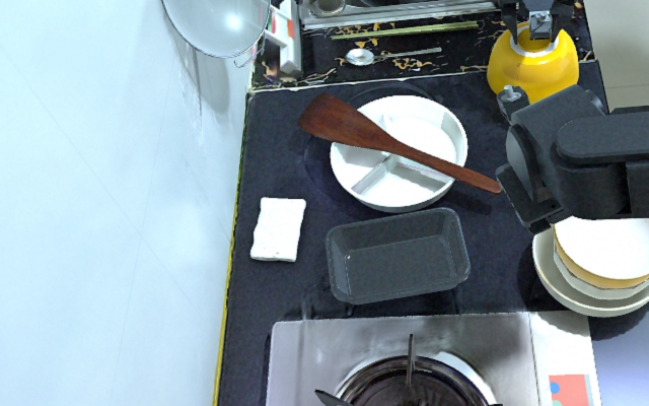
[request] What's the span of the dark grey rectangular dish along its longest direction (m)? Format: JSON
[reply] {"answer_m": 0.178}
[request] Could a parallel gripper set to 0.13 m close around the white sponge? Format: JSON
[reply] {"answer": true}
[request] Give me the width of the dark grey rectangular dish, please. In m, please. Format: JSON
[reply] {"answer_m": 0.109}
